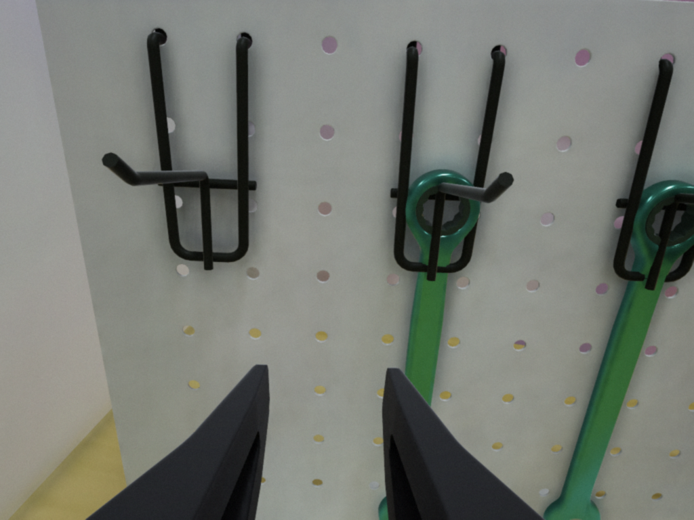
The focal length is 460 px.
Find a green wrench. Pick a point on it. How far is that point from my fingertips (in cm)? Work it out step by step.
Where the fingertips would meet: at (327, 385), depth ≈ 11.1 cm
Green wrench: at (423, 331), depth ≈ 17.2 cm
Forward = object depth − fingertip depth = 17.2 − 11.1 = 6.1 cm
Right of the fingertips ≈ 3.3 cm
Down from the fingertips ≈ -0.4 cm
Total distance = √(forward² + right² + down²) = √(6.1² + 3.3² + (-0.4)²) = 6.9 cm
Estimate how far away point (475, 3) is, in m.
0.136
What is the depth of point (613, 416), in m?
0.187
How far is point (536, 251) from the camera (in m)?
0.165
